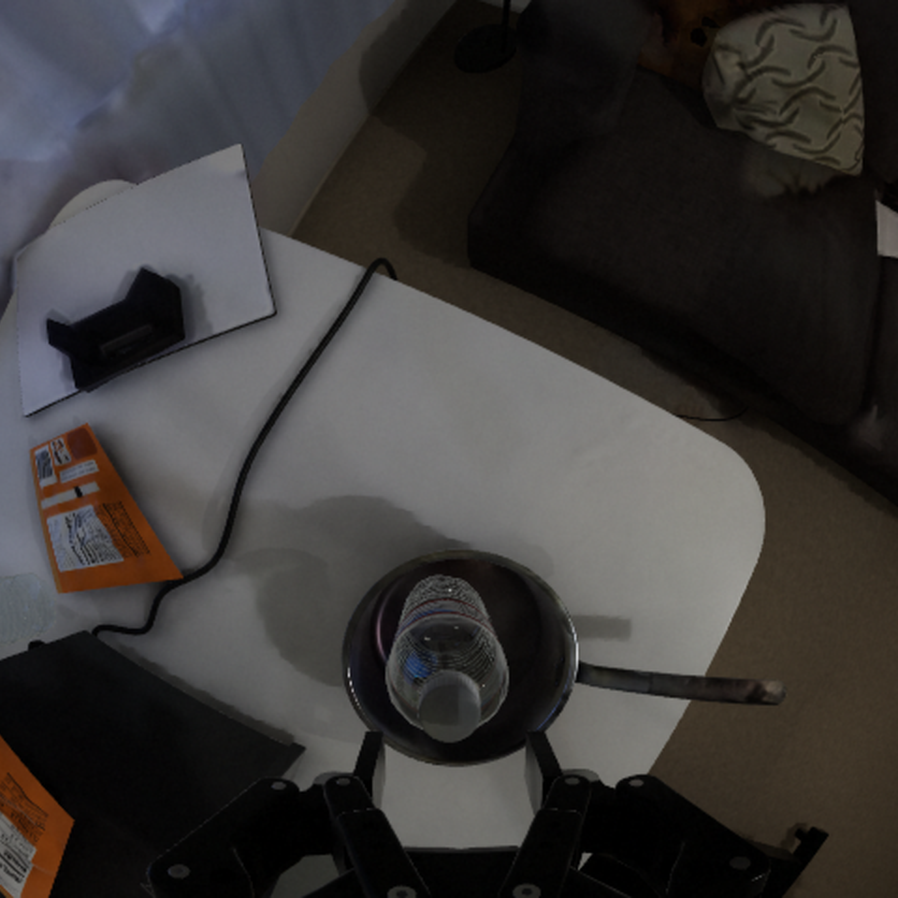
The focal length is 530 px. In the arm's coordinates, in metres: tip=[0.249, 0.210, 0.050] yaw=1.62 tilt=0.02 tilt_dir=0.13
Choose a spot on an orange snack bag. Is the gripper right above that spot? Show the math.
Orange snack bag: at (25, 827)
Going straight down, the gripper lands at: (454, 726)
Error right in the picture ≈ -0.245 m
Error up in the picture ≈ -0.102 m
Picture right, in the arm's axes = (cos(yaw), sin(yaw)) = (cos(1.62), sin(1.62)) = (-0.049, 0.999)
Picture up, in the arm's axes = (-sin(yaw), cos(yaw)) = (-0.999, -0.049)
Move = error right × picture right + error up × picture up = -0.245 × (-0.049, 0.999) + (-0.102) × (-0.999, -0.049) = (0.114, -0.240) m
Target = tip + move = (0.249, 0.210) + (0.114, -0.240) = (0.363, -0.030) m
Length of the move = √(0.114² + (-0.240)²) = 0.266 m
Lined up (within 0.02 m)? 0.266 ≥ 0.02, so no
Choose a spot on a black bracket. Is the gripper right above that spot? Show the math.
Black bracket: at (158, 317)
Going straight down, the gripper lands at: (454, 726)
Error right in the picture ≈ -0.249 m
Error up in the picture ≈ 0.244 m
Picture right, in the arm's axes = (cos(yaw), sin(yaw)) = (cos(1.62), sin(1.62)) = (-0.049, 0.999)
Picture up, in the arm's axes = (-sin(yaw), cos(yaw)) = (-0.999, -0.049)
Move = error right × picture right + error up × picture up = -0.249 × (-0.049, 0.999) + 0.244 × (-0.999, -0.049) = (-0.232, -0.261) m
Target = tip + move = (0.249, 0.210) + (-0.232, -0.261) = (0.017, -0.051) m
Length of the move = √((-0.232)² + (-0.261)²) = 0.349 m
Lined up (within 0.02 m)? 0.349 ≥ 0.02, so no
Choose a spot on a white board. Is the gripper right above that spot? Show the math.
White board: at (199, 253)
Going straight down, the gripper lands at: (454, 726)
Error right in the picture ≈ -0.228 m
Error up in the picture ≈ 0.311 m
Picture right, in the arm's axes = (cos(yaw), sin(yaw)) = (cos(1.62), sin(1.62)) = (-0.049, 0.999)
Picture up, in the arm's axes = (-sin(yaw), cos(yaw)) = (-0.999, -0.049)
Move = error right × picture right + error up × picture up = -0.228 × (-0.049, 0.999) + 0.311 × (-0.999, -0.049) = (-0.300, -0.243) m
Target = tip + move = (0.249, 0.210) + (-0.300, -0.243) = (-0.051, -0.033) m
Length of the move = √((-0.300)² + (-0.243)²) = 0.386 m
Lined up (within 0.02 m)? 0.386 ≥ 0.02, so no
